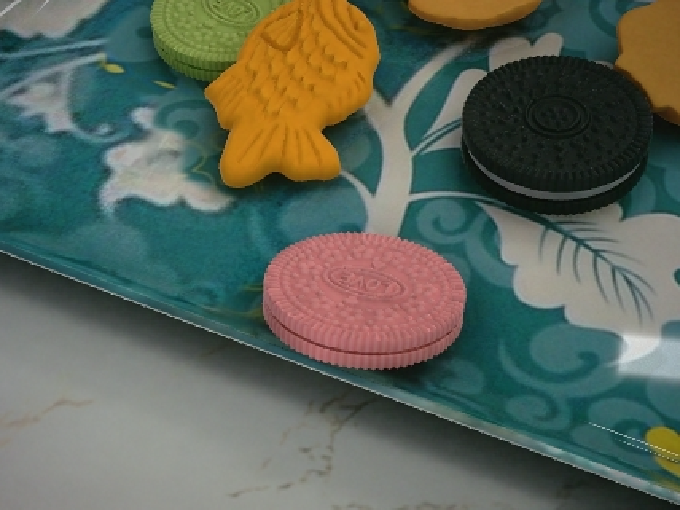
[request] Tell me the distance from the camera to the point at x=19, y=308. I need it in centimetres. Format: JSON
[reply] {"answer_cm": 35.0}
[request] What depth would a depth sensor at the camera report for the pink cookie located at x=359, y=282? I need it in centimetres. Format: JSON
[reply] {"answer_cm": 32.6}
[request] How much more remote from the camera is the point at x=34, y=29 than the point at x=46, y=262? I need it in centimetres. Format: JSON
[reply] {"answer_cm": 7.8}
